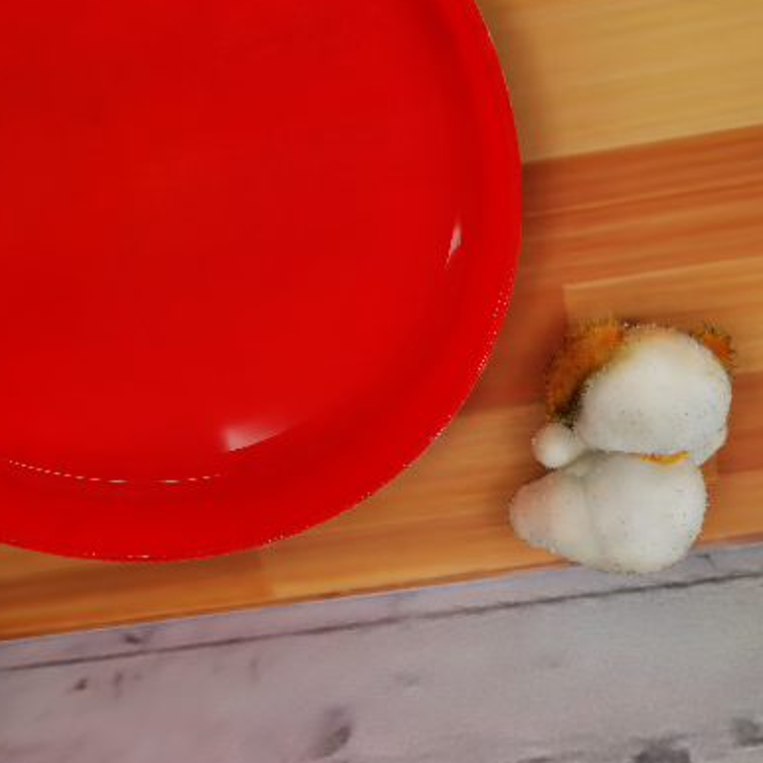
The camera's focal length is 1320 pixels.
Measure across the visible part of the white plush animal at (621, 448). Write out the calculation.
Physical size ≈ 5.9 cm
Edges: (595, 570), (648, 326)
Size in the image = sqrt((648 - 595)^2 + (570 - 326)^2) = 250 px
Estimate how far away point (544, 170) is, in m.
0.28
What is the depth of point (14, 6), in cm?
25.6
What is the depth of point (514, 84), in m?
0.27
